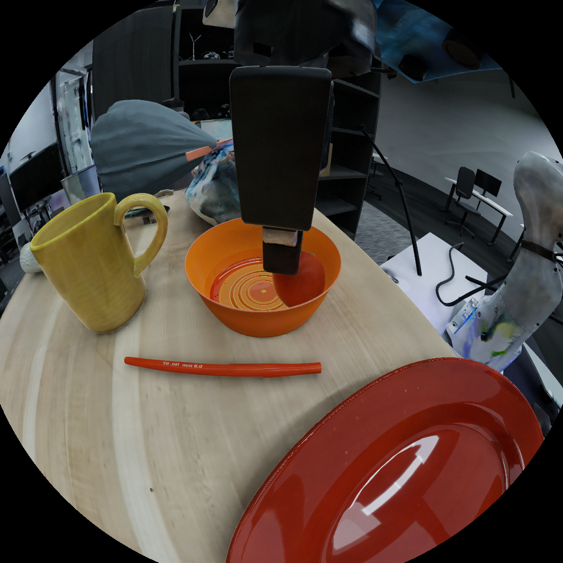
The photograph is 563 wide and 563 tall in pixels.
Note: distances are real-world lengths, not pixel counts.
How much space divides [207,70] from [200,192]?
1163mm

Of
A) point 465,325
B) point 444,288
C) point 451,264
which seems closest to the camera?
point 465,325

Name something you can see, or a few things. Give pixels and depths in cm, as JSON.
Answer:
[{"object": "red pen", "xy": [186, 367], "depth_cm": 12.6}, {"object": "yellow mug", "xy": [107, 284], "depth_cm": 12.4}]

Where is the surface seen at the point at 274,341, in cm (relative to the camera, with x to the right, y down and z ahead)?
(-0.5, 4.6, 15.6)

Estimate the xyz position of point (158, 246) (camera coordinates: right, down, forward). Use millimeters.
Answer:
(-104, -30, 156)

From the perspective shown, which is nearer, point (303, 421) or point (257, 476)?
point (257, 476)

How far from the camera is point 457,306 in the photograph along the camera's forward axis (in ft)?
1.296

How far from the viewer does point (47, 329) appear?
130mm

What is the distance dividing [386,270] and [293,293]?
455mm

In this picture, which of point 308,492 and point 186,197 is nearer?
point 308,492

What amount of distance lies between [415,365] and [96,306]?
0.782 feet

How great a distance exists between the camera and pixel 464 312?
0.359 meters

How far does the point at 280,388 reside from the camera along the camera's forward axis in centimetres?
12.9

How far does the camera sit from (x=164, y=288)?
190mm

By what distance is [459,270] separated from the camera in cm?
54.5

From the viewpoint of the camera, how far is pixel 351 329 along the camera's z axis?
166 millimetres

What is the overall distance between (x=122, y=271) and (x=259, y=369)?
132 millimetres

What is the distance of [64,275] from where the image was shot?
9.2 cm
